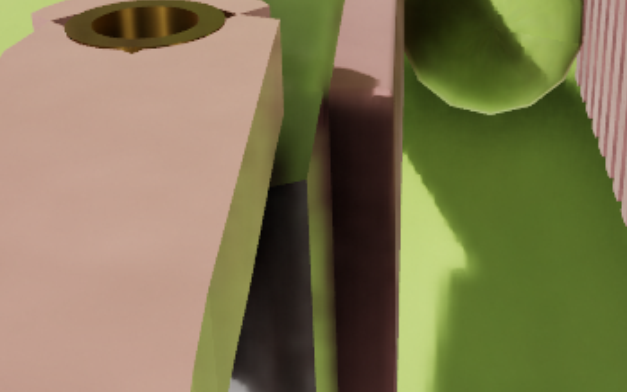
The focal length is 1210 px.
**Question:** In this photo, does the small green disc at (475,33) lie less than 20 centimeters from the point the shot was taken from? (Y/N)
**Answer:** Y

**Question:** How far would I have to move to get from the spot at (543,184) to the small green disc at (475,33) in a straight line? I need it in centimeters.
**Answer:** roughly 2.6 centimeters

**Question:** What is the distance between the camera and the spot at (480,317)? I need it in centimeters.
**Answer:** Looks like 12.8 centimeters.

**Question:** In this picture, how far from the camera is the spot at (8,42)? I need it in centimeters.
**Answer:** 12.6 centimeters.

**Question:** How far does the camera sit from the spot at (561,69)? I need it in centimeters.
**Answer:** Maybe 10.7 centimeters.

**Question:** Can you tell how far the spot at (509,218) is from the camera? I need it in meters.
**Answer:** Roughly 0.125 meters from the viewpoint.

